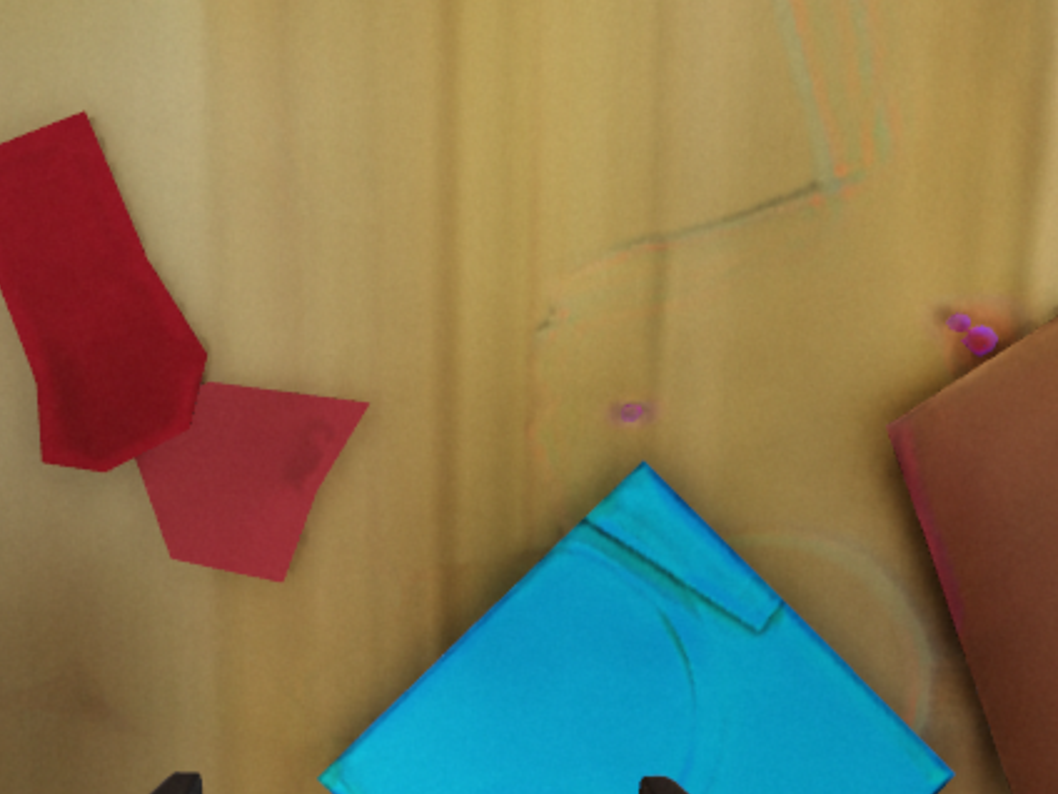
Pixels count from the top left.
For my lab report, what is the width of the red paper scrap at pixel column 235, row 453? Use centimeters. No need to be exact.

Around 3 centimeters.

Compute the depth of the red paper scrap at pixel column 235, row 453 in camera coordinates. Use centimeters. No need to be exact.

Around 19 centimeters.

